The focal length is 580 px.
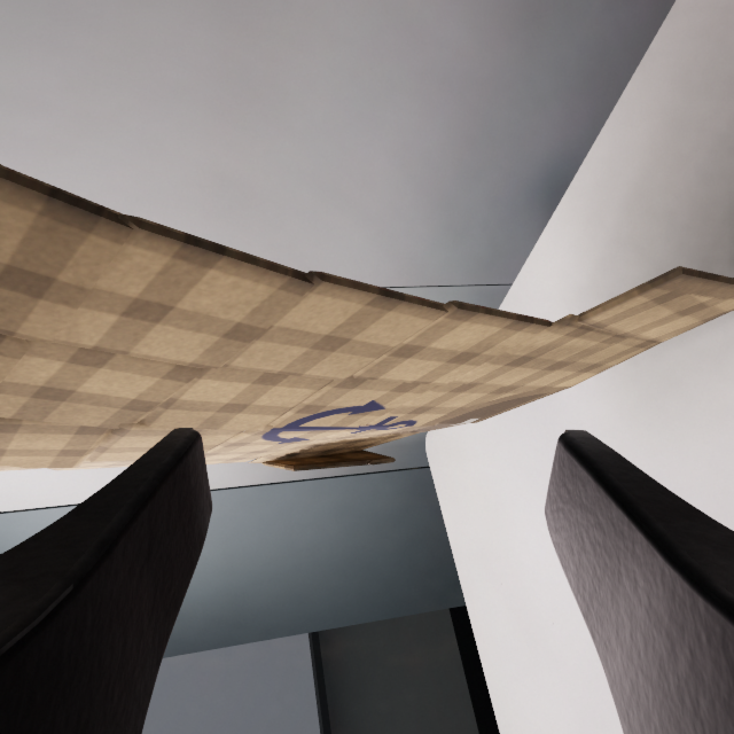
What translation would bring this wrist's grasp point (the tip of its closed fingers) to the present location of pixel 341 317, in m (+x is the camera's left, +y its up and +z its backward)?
(0.013, 0.042, -0.113)

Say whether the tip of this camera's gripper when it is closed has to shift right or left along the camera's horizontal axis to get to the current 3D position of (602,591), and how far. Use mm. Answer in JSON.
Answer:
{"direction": "right", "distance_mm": 38}

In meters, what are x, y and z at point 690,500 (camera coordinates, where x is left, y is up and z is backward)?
(-0.230, -0.095, -0.410)

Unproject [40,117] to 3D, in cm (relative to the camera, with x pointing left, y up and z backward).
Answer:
(30.0, 22.9, -53.0)

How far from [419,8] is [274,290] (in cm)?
43.8

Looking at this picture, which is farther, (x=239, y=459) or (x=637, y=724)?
(x=239, y=459)

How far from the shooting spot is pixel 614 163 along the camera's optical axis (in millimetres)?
467

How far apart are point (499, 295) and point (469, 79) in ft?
1.118

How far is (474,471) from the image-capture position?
30.02 inches

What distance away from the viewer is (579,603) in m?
0.108

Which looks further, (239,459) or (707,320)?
(239,459)

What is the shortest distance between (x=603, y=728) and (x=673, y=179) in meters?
0.475

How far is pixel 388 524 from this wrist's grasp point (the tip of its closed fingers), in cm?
104.4

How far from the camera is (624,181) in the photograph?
17.99 inches

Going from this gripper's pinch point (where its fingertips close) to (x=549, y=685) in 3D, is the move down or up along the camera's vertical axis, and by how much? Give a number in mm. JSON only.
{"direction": "down", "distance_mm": 315}

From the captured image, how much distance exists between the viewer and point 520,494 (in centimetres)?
64.8

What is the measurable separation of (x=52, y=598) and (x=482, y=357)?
0.266 m

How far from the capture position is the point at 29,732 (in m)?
0.061

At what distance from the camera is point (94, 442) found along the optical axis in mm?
320

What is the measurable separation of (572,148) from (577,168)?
0.032 m

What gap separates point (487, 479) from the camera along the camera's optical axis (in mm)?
724

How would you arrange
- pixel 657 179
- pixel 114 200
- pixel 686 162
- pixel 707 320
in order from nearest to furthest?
pixel 707 320 → pixel 686 162 → pixel 657 179 → pixel 114 200

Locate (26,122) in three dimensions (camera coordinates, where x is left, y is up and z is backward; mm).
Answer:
(313, 225, -531)

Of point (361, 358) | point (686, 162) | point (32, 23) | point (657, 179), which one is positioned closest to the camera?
point (361, 358)

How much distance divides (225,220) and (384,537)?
721 mm

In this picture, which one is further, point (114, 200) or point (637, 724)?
point (114, 200)

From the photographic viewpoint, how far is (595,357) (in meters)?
0.362
